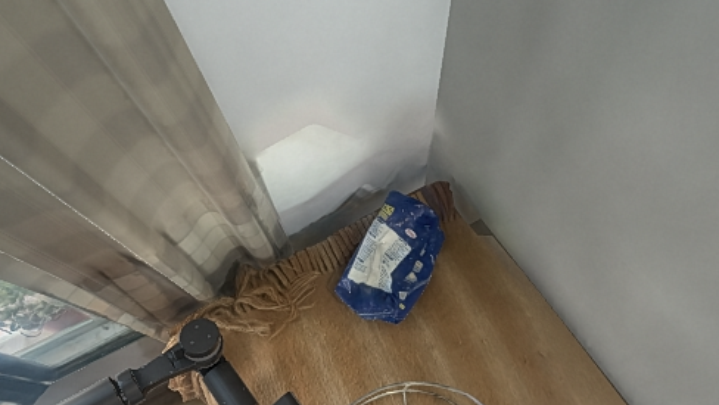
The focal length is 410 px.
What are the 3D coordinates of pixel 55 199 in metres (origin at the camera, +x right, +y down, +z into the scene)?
(-0.354, -0.002, 0.529)

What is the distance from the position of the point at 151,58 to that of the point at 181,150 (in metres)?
0.14

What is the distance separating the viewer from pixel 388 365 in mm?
777

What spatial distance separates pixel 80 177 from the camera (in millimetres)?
517

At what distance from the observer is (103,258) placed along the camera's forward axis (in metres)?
0.66

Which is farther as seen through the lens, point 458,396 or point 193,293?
point 193,293

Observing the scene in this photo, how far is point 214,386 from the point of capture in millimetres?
672

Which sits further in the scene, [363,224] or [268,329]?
[363,224]

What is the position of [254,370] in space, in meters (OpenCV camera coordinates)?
(-0.196, 0.320, 0.793)

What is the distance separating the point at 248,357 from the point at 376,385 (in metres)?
0.25

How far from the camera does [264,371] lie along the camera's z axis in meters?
0.79

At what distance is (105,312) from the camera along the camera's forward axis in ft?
2.78

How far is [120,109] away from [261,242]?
36.6 centimetres

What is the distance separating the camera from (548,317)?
2.622ft

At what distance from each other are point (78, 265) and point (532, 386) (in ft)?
2.57

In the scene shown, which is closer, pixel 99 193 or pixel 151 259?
pixel 99 193

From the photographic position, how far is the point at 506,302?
821 mm
